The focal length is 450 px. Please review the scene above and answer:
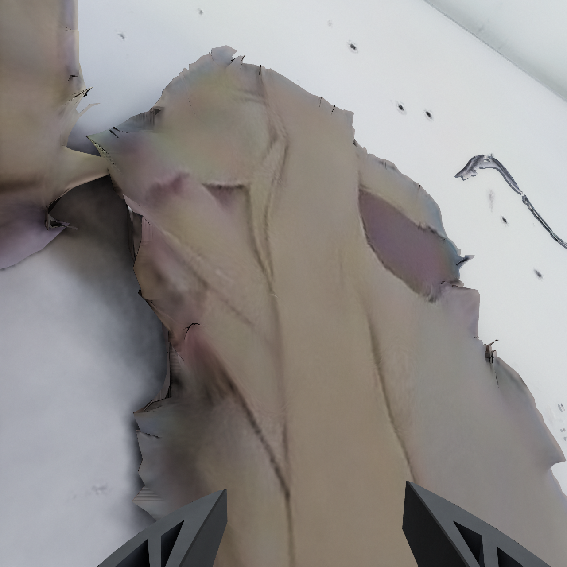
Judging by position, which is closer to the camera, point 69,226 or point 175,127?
point 69,226

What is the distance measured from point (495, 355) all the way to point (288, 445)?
198mm

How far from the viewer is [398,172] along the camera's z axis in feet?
1.318

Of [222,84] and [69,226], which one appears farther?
[222,84]

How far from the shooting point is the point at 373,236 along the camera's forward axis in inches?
13.64

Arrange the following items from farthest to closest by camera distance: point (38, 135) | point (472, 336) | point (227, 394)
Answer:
point (472, 336) > point (38, 135) > point (227, 394)

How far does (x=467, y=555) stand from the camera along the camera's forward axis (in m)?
0.095

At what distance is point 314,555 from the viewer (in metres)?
0.212

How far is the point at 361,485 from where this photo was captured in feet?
0.798

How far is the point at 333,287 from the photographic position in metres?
0.299

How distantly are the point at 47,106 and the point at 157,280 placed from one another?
4.91 inches

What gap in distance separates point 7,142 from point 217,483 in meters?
0.195

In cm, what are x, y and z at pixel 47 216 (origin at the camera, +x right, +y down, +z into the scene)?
(-13.8, -3.9, 26.5)

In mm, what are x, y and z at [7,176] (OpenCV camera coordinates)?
(-140, -55, 230)

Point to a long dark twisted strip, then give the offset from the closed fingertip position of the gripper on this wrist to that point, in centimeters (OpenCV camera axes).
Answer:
(477,164), offset (23.2, -21.0, 43.8)

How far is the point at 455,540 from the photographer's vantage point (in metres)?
0.100

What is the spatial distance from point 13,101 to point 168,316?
5.42 inches

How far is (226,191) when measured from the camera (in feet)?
0.962
